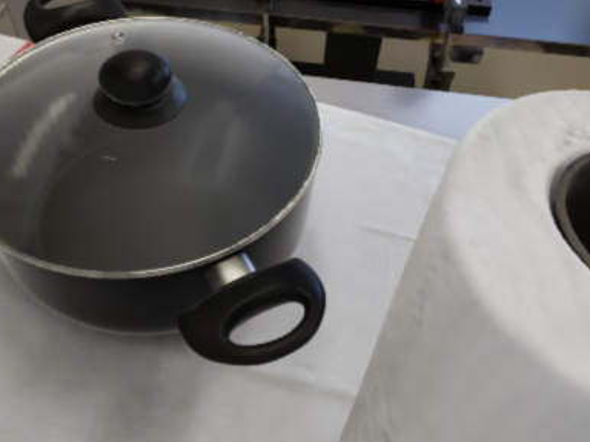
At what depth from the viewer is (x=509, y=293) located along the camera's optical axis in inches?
4.16

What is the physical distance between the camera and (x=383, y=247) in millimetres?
454

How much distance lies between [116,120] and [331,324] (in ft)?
0.685

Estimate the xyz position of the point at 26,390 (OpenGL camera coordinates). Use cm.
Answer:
(-17.8, -11.2, -36.2)

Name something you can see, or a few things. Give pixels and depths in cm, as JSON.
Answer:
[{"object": "clear glass lid", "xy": [54, 148], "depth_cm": 33.1}, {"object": "white paper towel roll", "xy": [564, 424], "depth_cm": 10.5}, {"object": "black pot", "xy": [135, 303], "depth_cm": 33.1}]

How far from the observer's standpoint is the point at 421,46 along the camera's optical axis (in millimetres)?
2099

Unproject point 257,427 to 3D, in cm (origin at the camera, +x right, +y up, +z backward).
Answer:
(-2.5, -13.5, -36.1)

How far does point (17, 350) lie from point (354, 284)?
0.813ft

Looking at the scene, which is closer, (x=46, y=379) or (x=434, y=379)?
(x=434, y=379)

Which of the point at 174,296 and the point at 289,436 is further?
the point at 289,436

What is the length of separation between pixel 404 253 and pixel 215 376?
180 mm

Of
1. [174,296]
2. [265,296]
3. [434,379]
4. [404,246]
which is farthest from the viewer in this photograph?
[404,246]

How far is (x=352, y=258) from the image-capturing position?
0.446 metres

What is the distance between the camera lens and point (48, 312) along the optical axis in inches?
15.60

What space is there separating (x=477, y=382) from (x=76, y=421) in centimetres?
31.0

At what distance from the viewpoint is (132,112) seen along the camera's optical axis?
1.113 ft

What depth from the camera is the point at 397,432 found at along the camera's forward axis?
0.171 metres

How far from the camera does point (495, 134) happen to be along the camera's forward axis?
132 mm
